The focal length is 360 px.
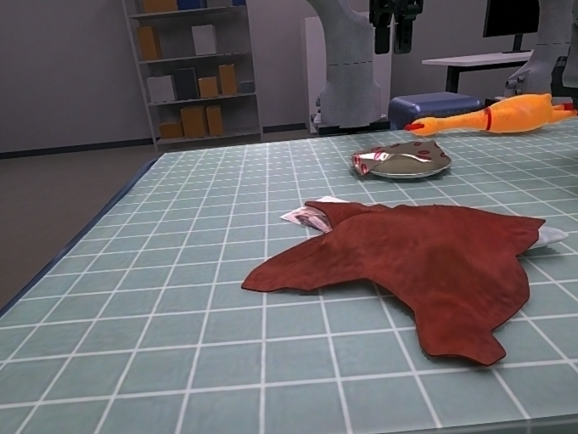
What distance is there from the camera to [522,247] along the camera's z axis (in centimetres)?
31.0

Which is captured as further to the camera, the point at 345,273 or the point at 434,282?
the point at 345,273

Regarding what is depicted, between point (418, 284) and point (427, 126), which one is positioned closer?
point (418, 284)

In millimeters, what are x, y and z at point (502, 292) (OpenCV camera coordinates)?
(160, 57, 279)

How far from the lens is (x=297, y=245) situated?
38.1 cm

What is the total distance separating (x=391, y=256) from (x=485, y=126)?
0.577m

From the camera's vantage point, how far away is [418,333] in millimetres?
253

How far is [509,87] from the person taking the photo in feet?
3.169

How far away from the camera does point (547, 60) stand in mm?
863

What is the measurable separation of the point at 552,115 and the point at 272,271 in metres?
0.684

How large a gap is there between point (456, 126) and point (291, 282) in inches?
23.99

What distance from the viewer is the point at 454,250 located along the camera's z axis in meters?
0.297

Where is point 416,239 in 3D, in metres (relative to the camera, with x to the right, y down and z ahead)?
(0.106, 0.019, 0.305)

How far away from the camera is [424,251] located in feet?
0.974

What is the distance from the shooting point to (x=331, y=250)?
326 millimetres

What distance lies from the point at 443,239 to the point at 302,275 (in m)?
0.120

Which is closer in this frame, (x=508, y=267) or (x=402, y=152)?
(x=508, y=267)
